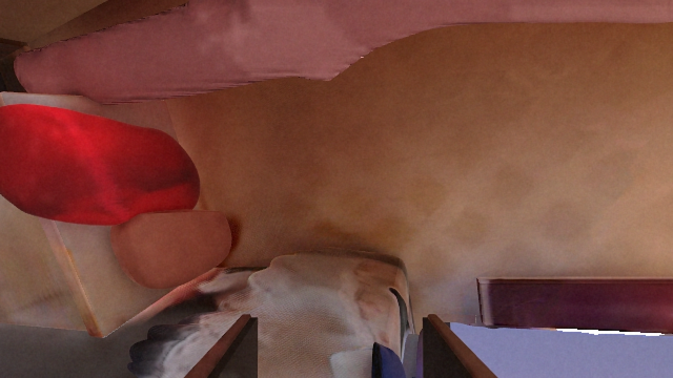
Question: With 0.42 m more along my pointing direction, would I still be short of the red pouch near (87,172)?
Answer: no

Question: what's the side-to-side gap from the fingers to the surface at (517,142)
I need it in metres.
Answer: Maybe 0.225 m right.

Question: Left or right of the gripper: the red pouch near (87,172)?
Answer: From what I can see, left.

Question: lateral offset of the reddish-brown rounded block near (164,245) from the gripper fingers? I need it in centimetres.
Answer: Maybe 22.4 cm left.

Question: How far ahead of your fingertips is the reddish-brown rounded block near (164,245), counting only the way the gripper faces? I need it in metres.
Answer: Something like 0.243 m.

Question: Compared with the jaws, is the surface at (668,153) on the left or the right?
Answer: It's right for the surface at (668,153).

